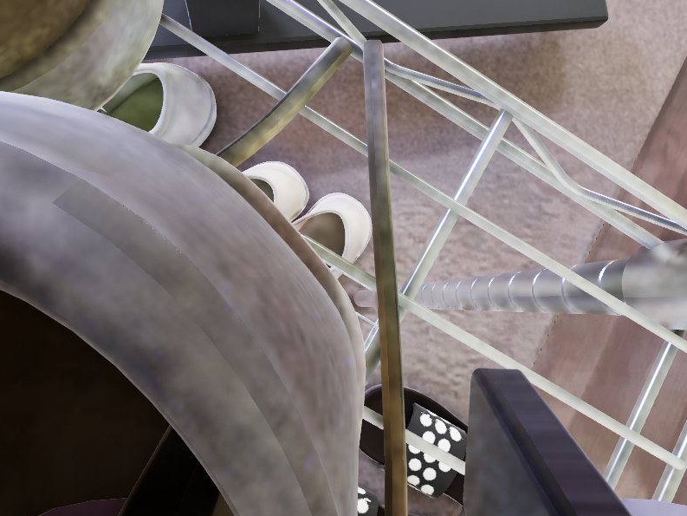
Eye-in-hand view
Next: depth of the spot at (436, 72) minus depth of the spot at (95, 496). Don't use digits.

twenty-seven inches

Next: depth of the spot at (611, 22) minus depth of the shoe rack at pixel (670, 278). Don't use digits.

twenty-six inches

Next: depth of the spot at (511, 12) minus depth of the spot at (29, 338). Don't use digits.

twenty-six inches

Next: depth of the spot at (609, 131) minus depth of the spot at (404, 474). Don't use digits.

twenty-seven inches

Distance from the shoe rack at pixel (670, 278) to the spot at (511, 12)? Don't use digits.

twenty-seven inches

